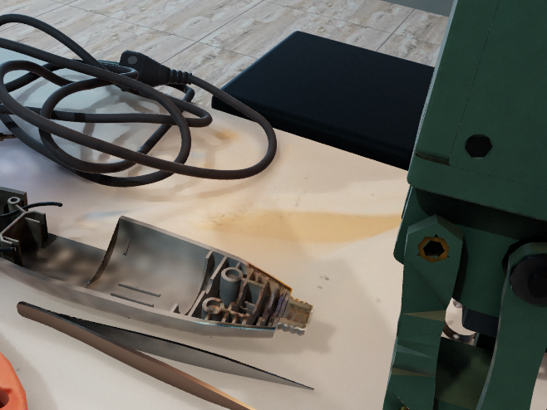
Between the dark grey power cord at pixel [135, 74] and the grey power tool housing at pixel [75, 270], the greater distance from the camera belongs to the dark grey power cord.
Measured point to point, the tweezers at pixel [115, 339] and pixel [276, 100] are 89.6 centimeters apart.
Of pixel [456, 298] and the tweezers at pixel [115, 339], the more distant from the viewpoint is the tweezers at pixel [115, 339].
Compared with pixel [541, 41], pixel [246, 367] is farther from the lens by 14.7 centimeters.
Of pixel [490, 4] and pixel [60, 237], the one in front from the camera's view is pixel [490, 4].
